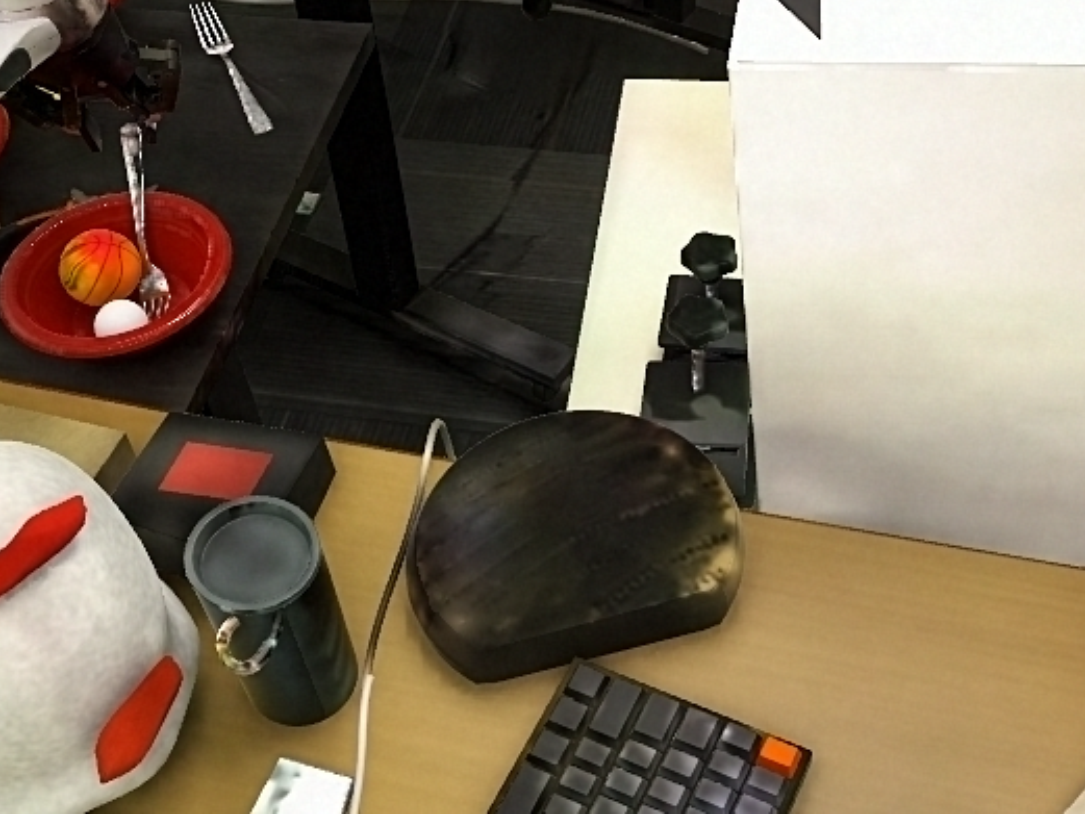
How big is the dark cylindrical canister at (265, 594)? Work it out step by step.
True span ≈ 14.5 cm
Endpoints: (234, 499), (309, 724)
Span in pixels = sqrt((309 - 234)^2 + (724 - 499)^2) = 237 px
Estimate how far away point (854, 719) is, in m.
0.88
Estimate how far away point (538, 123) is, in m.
2.46
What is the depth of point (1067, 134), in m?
0.82
